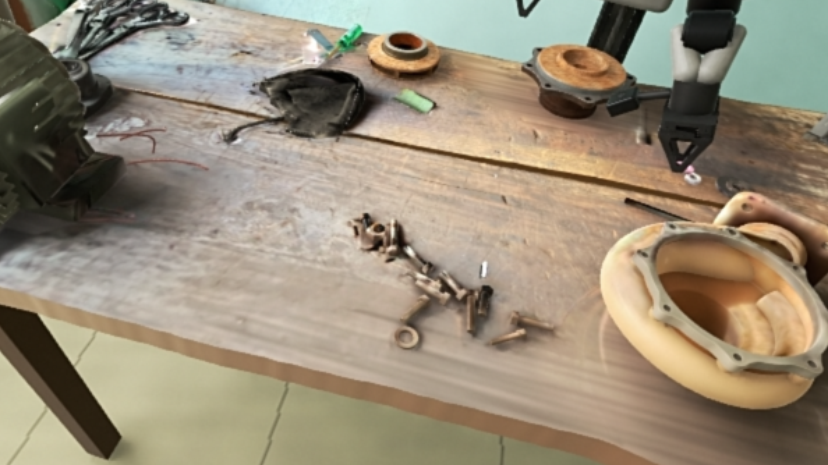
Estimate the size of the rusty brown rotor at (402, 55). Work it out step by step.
Actual size: about 14.1 cm
Opposite edges: (368, 55), (440, 55)
Apparent size = 440 - 368 = 72 px
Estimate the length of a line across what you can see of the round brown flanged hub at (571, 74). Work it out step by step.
Actual size: about 13.8 cm
Opposite edges: (538, 99), (603, 52)
Apparent size = sqrt((603 - 538)^2 + (99 - 52)^2) = 80 px
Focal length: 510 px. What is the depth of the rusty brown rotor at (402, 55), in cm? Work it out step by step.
Depth = focal length * actual size / apparent size = 510 * 14.1 / 72 = 99.9 cm
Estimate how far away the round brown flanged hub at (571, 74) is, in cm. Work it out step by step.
Depth = focal length * actual size / apparent size = 510 * 13.8 / 80 = 88.0 cm
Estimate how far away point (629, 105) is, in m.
0.753
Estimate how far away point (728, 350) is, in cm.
47.1
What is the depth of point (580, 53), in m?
0.917
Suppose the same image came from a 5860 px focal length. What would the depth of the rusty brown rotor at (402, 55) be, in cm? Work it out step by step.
Depth = focal length * actual size / apparent size = 5860 * 14.1 / 72 = 1147.6 cm
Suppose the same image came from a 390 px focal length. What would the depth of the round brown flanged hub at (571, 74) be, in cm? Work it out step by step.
Depth = focal length * actual size / apparent size = 390 * 13.8 / 80 = 67.3 cm
